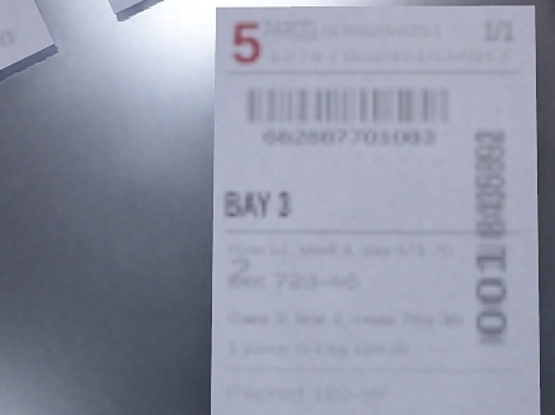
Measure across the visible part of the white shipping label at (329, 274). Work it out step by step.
Physical size ≈ 7.6 cm
Edges: (212, 274), (538, 274)
Size in pixels = 538 - 212 = 326 px
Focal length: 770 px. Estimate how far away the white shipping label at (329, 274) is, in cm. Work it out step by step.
Distance from the camera = focal length * physical size / size in pixels = 770 * 7.6 / 326 = 18.0 cm
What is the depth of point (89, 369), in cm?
18.2
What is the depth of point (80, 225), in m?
0.18
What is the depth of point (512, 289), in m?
0.18
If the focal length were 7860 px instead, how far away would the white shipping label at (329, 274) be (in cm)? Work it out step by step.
Distance from the camera = focal length * physical size / size in pixels = 7860 * 7.6 / 326 = 183.2 cm
